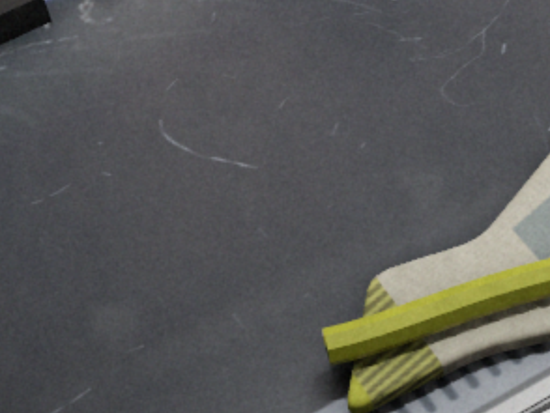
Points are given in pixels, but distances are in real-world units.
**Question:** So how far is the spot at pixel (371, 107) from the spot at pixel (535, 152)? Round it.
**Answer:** About 9 cm, straight-line.

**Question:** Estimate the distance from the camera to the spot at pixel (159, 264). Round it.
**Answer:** Roughly 78 cm from the viewpoint.

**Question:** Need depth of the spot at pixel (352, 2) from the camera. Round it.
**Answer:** It's about 89 cm away.

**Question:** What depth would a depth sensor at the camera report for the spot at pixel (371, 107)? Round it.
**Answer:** 83 cm or so.

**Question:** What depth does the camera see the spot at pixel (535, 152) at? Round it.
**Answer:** It's 80 cm away.

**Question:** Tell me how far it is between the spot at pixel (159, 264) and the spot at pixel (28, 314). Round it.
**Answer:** Roughly 7 cm.

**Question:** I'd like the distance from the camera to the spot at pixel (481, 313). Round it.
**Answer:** It's about 71 cm away.

